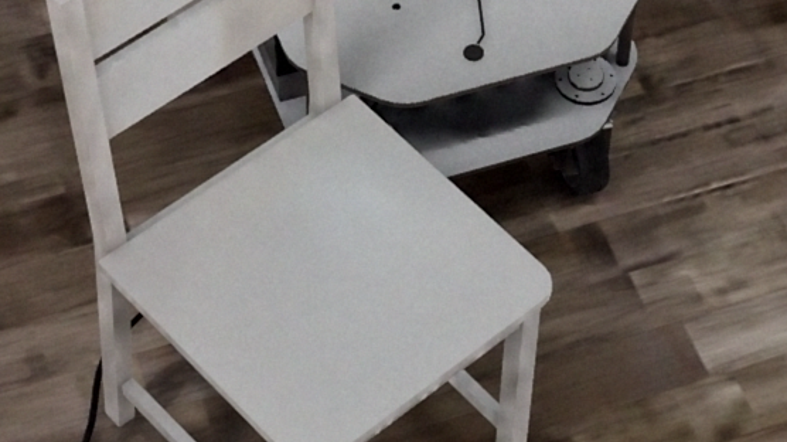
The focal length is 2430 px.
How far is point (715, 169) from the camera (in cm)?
361.6
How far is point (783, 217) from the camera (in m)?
3.568
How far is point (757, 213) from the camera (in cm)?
356.9
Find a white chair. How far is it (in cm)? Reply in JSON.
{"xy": [347, 332], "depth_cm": 286.8}
